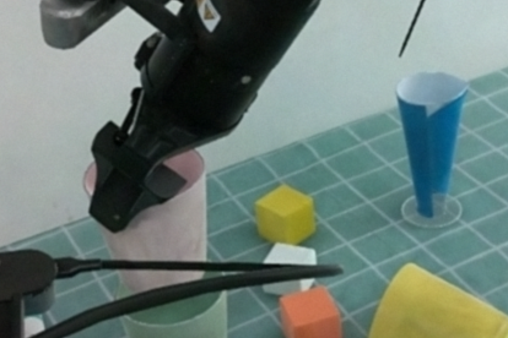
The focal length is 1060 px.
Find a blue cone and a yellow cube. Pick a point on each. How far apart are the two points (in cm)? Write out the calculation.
Blue cone: at (434, 208), depth ≈ 89.4 cm
Yellow cube: at (295, 210), depth ≈ 86.6 cm
Offset across the image ≈ 11.7 cm
Depth offset = 89.4 − 86.6 = 2.8 cm
Total distance = √(offset across the image² + depth offset²) = √(11.7² + 2.8²) = 12.0 cm
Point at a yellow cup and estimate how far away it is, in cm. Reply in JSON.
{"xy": [426, 326], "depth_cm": 70.5}
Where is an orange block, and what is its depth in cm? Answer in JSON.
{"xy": [318, 332], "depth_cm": 75.9}
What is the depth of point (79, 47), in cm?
86.3
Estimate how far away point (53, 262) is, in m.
0.47
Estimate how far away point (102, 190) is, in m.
0.61
